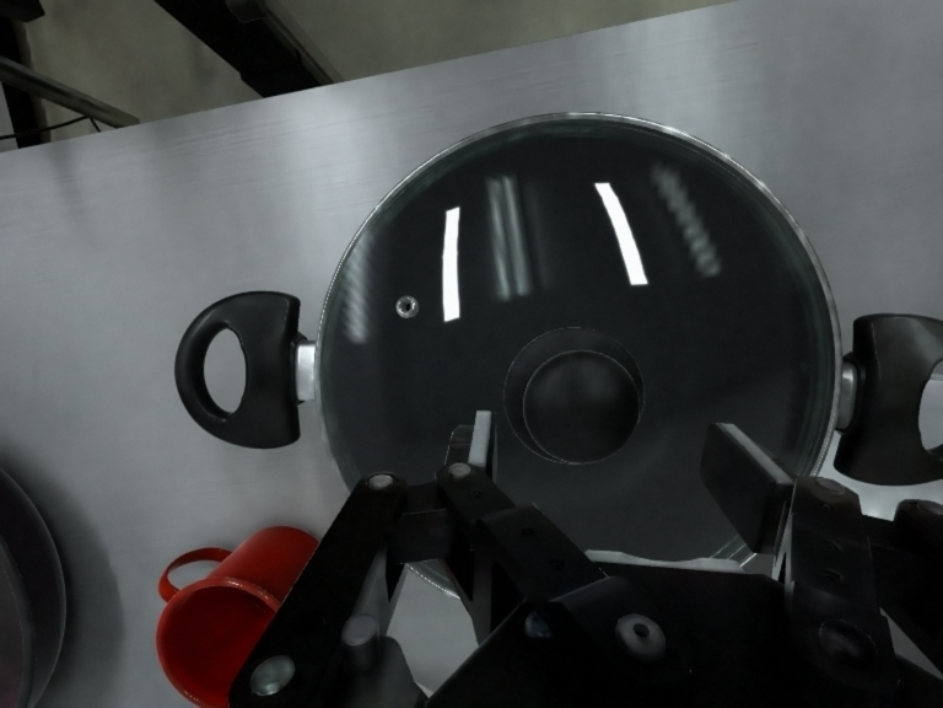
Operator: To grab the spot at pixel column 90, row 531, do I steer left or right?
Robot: That's left.
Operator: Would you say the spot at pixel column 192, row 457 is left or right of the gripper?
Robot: Left, I think.
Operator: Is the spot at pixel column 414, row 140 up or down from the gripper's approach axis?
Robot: Move the gripper up.
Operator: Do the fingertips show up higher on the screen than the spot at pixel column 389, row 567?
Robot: Yep.
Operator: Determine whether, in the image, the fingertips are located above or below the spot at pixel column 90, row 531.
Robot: The fingertips appear above the spot at pixel column 90, row 531 in the image.
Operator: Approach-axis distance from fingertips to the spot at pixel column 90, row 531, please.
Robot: Looks like 13.7 cm.
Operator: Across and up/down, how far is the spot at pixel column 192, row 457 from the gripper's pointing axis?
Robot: Shift 27.0 cm to the left and 10.6 cm down.
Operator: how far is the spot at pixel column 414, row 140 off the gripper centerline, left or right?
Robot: That's 9.6 cm to the left.
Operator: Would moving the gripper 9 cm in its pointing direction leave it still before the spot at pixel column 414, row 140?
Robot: Yep.
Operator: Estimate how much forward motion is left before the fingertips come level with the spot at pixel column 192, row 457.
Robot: Looks like 14.9 cm.
